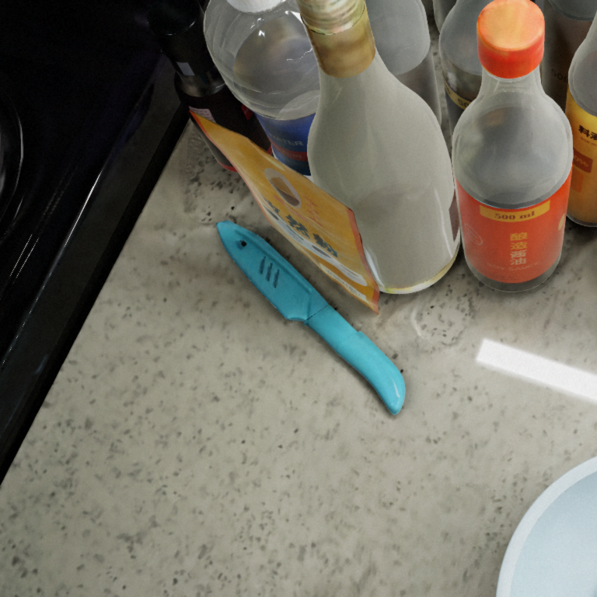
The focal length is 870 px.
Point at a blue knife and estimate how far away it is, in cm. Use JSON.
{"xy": [357, 357], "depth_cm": 58.8}
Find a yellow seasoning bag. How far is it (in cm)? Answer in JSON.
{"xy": [288, 197], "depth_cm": 50.6}
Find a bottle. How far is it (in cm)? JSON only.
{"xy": [497, 221], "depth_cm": 49.5}
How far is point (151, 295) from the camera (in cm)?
64.3
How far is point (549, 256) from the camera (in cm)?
55.9
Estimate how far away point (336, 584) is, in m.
0.551
